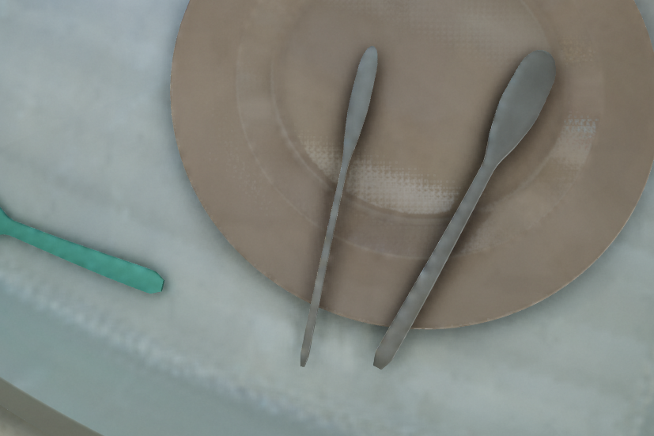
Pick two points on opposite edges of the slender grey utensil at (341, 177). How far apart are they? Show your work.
Real size ≈ 16.0 cm
Endpoints: (300, 358), (372, 45)
Size in pixels = √((372 - 300)² + (358 - 45)²) = 321 px
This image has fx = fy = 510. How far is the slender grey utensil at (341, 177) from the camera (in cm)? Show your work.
Distance = focal length · real size / size in pixels = 510 · 16.0 / 321 = 25.4 cm
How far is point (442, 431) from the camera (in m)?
0.262
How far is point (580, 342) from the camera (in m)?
0.267
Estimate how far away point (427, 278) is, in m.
0.237
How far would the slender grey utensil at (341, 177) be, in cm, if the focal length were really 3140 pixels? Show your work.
Distance = focal length · real size / size in pixels = 3140 · 16.0 / 321 = 156.5 cm
